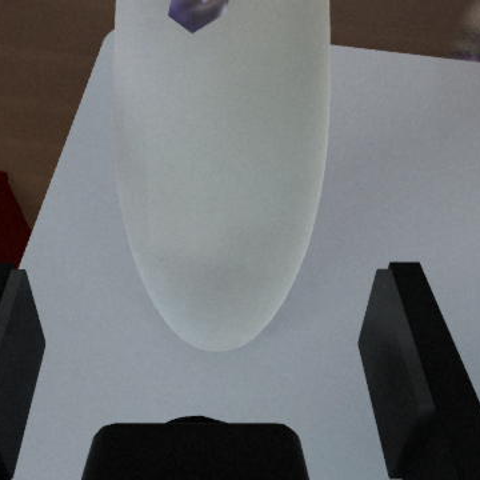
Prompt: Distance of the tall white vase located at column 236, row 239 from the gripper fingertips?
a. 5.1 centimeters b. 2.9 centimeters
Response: a

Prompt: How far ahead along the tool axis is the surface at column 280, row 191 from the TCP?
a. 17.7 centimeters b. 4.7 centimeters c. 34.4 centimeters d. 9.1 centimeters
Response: b

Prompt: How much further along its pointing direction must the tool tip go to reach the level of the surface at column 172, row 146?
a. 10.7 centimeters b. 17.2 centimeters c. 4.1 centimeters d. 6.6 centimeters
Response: c

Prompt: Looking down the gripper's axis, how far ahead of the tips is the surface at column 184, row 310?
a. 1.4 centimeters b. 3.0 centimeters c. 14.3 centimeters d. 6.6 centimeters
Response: d

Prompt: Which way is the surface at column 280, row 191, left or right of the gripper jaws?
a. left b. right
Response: b

